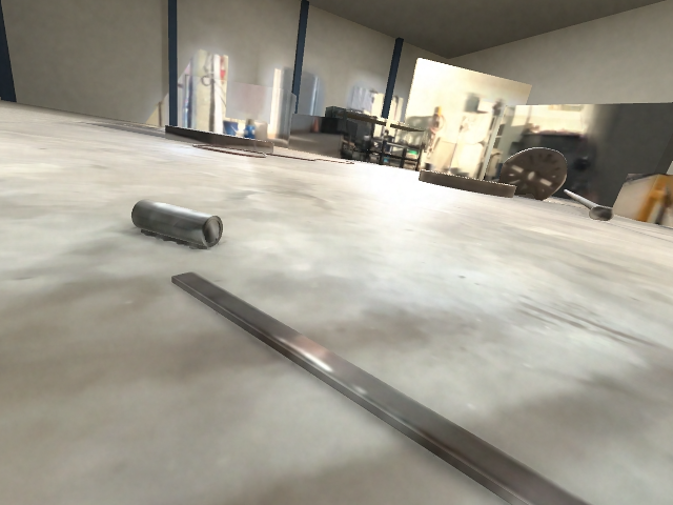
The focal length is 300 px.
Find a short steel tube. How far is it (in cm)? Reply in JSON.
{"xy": [190, 230], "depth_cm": 28.2}
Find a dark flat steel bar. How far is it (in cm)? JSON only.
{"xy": [394, 412], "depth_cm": 13.2}
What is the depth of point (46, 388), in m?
0.121
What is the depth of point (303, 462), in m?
0.110
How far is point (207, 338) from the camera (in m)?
0.166
